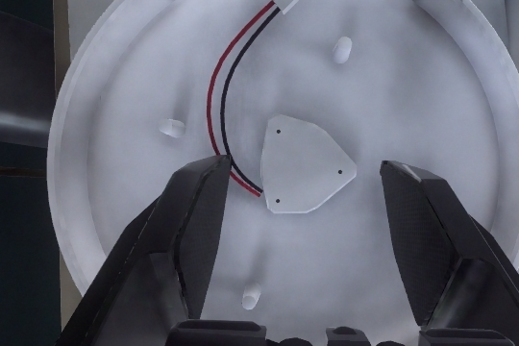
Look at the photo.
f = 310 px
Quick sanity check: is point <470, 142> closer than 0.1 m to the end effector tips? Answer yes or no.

yes

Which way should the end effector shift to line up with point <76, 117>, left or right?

Looks like left.

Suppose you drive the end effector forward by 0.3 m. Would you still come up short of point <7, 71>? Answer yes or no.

no

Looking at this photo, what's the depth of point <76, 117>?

That's 0.111 m.

